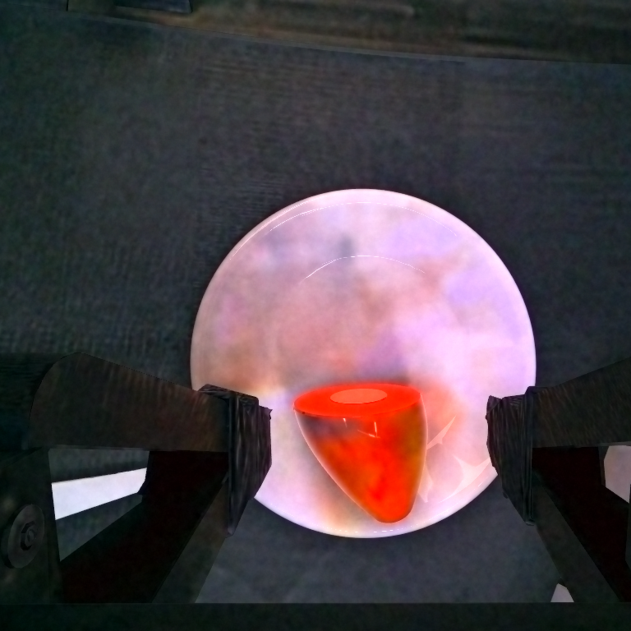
[request] Moving forward 4cm along where it's aimed, does the hand stay short of the point at 9,346? Return a boolean.
[reply] false
[request] Test item: indicate whether the point at 426,283 is located left or right of the gripper.
[reply] right
[request] you need to point at the point at 9,346 - up or down in your camera picture?
[reply] up
[request] Going 6cm along the direction the fingers point: short of the point at 426,283 still? Return a boolean.
[reply] false
[request] Operator question: is the point at 9,346 to the gripper's left in this view? Return a boolean.
[reply] true
[request] Looking through the gripper camera, what's the vertical distance between the gripper's aim line and the point at 426,283?
[reply] 3.0cm up
